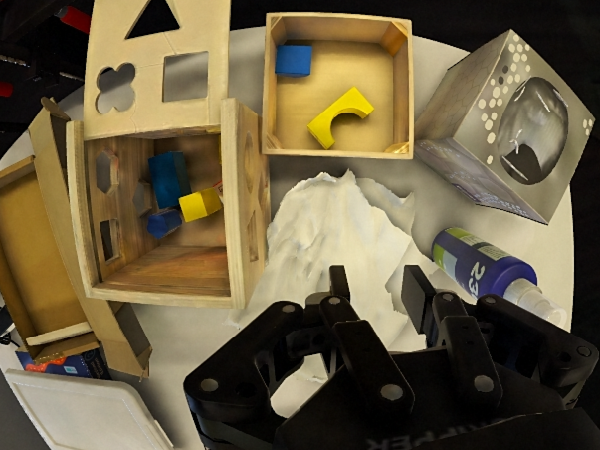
<question>Move the end effector until it points at the blue block @ (297, 55) — how far in each direction, sideways and vertical?
Options: 2.0 inches to the right, 6.2 inches down | 2.0 inches to the left, 6.2 inches down | 2.0 inches to the left, 6.2 inches up | 2.0 inches to the right, 6.2 inches up</question>
<answer>2.0 inches to the left, 6.2 inches up</answer>
<question>What's the approach distance from the fingertips to the blue block @ (297, 55)?
Options: 6.6 inches | 4.1 inches</question>
<answer>6.6 inches</answer>
<question>Shift needed to aim at the grey tissue box @ (492, 124), excluding any forward motion?
Options: 3.7 inches to the left, 3.5 inches down | 3.7 inches to the right, 3.5 inches down | 3.7 inches to the right, 3.5 inches up | 3.7 inches to the left, 3.5 inches up</question>
<answer>3.7 inches to the right, 3.5 inches up</answer>
<question>If we only count the gripper's forward direction, how far is the wooden shape sorter box @ (224, 241) from the fingertips?
Options: 23.3 inches | 3.4 inches | 12.3 inches | 6.5 inches</question>
<answer>6.5 inches</answer>
<question>lateral delta fingertips to pixel (277, 151)
Options: 2.5 inches to the right | 2.5 inches to the left</question>
<answer>2.5 inches to the left</answer>
